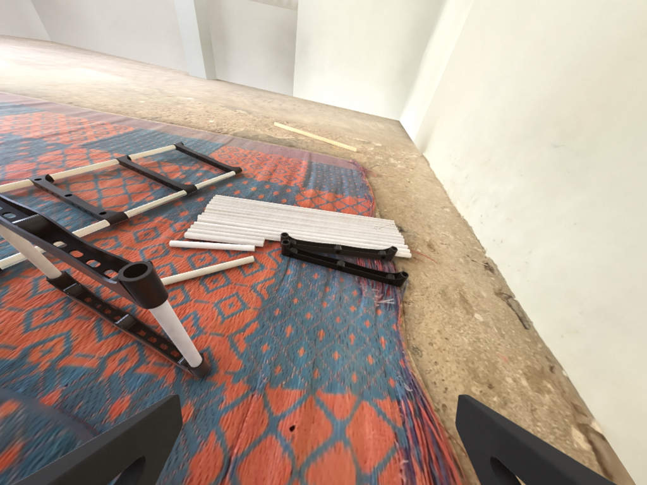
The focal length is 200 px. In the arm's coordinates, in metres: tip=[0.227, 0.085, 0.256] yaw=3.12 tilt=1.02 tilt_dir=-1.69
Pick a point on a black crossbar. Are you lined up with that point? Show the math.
Black crossbar: at (354, 269)
Where the gripper would land if lowered straight down: (285, 453)
Error right in the picture ≈ 0.115 m
Error up in the picture ≈ 0.293 m
Picture right, in the arm's axes = (cos(yaw), sin(yaw)) = (cos(3.12), sin(3.12)) = (-1.000, 0.022)
Picture up, in the arm's axes = (-sin(yaw), cos(yaw)) = (-0.022, -1.000)
Move = error right × picture right + error up × picture up = 0.115 × (-1.000, 0.022) + 0.293 × (-0.022, -1.000) = (-0.121, -0.290) m
Target = tip + move = (0.227, 0.085) + (-0.121, -0.290) = (0.106, -0.205) m
Distance to move = √((-0.121)² + (-0.290)²) = 0.314 m
Lined up (within 0.02 m)? 0.314 ≥ 0.02, so no
